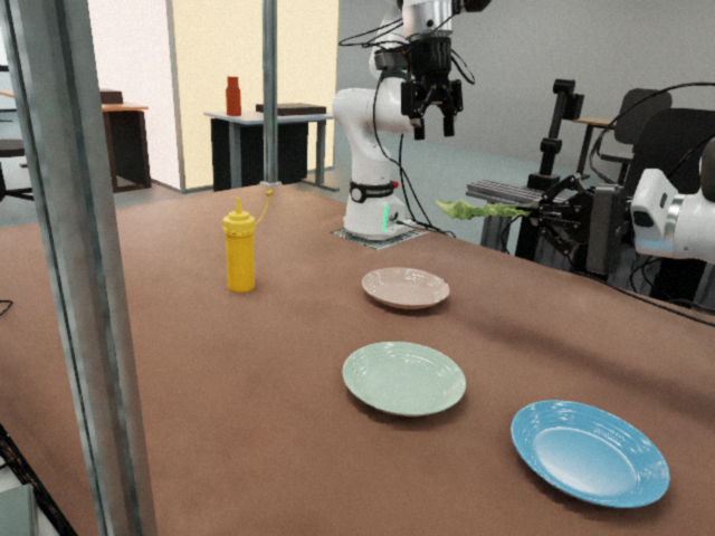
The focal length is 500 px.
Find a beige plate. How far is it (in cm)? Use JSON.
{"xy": [418, 283], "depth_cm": 119.3}
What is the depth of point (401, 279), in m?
1.20
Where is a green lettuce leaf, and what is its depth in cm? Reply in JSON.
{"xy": [461, 209], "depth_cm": 88.0}
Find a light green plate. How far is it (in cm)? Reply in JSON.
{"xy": [411, 373], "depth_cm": 85.1}
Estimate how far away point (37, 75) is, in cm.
30.0
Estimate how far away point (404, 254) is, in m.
1.39
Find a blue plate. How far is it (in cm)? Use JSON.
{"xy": [562, 439], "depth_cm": 72.2}
